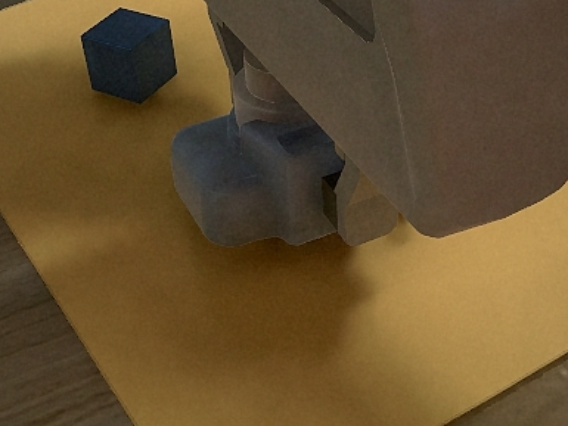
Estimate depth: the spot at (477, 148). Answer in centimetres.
19.0
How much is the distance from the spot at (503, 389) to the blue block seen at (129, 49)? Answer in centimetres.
19.1
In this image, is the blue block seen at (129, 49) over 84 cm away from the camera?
no
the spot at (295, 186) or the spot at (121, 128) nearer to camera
spot at (295, 186)
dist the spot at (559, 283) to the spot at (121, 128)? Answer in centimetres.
17.4
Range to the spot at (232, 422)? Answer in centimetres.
25.5
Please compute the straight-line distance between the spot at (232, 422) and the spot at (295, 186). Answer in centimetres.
6.9
